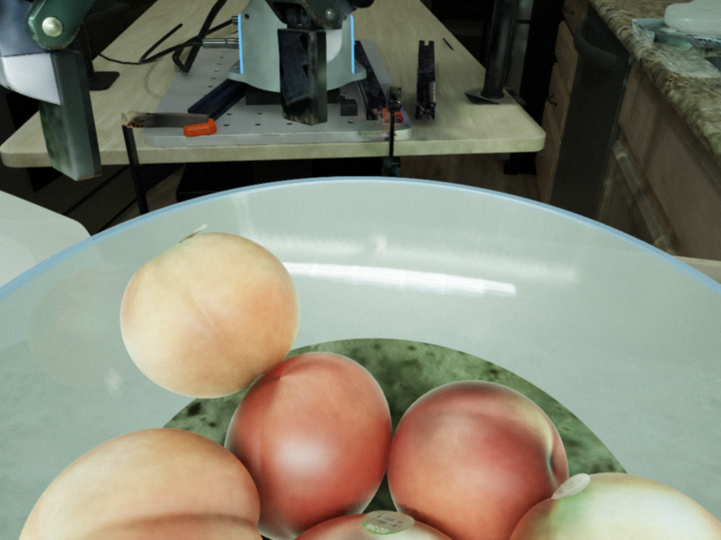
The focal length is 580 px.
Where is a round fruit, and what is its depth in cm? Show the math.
Position in the image: (241, 319)
Endpoints: (136, 365), (284, 265)
Apparent size = sqrt((284 - 136)**2 + (365 - 265)**2) = 179 px
Real size ~ 6.4 cm
Depth = focal length * real size / apparent size = 580 * 6.4 / 179 = 20.7 cm
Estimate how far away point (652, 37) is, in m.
1.023
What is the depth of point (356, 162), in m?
1.351
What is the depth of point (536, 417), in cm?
20.7
